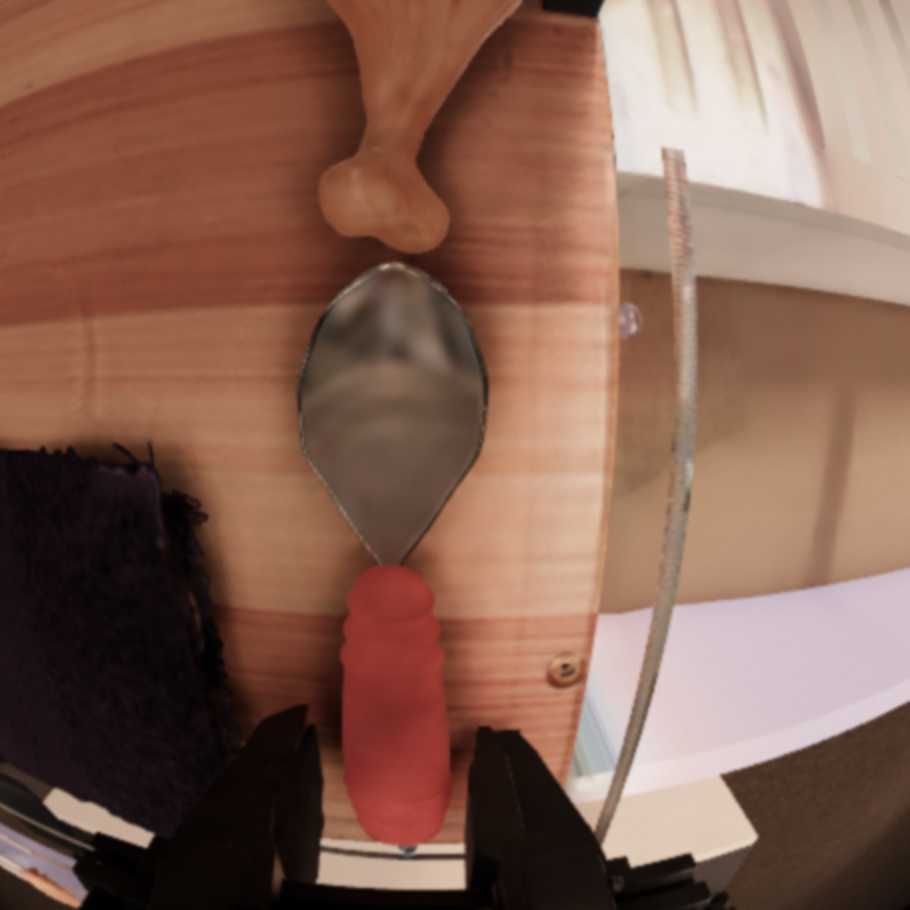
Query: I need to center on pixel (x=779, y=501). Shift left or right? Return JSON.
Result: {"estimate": "right"}
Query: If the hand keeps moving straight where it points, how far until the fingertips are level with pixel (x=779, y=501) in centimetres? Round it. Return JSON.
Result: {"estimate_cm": 11}
